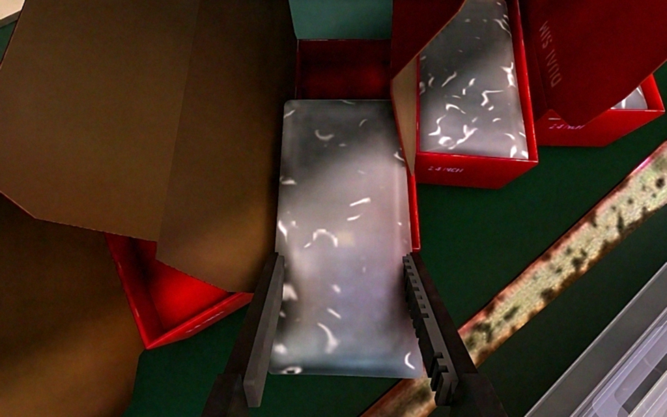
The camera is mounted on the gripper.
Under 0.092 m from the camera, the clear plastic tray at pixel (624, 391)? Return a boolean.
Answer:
false
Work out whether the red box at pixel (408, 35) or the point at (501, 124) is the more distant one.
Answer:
Comparing how far the red box at pixel (408, 35) and the point at (501, 124) are from the camera, the farther is the point at (501, 124).
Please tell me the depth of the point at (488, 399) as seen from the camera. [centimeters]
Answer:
In camera coordinates, the point at (488, 399) has a depth of 6.8 cm.
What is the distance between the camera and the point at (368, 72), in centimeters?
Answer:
From the viewpoint of this photo, the point at (368, 72) is 20.2 cm away.
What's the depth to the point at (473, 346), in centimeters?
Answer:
Looking through the camera, the point at (473, 346) is about 17.5 cm away.
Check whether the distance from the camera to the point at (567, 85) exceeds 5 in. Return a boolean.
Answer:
true
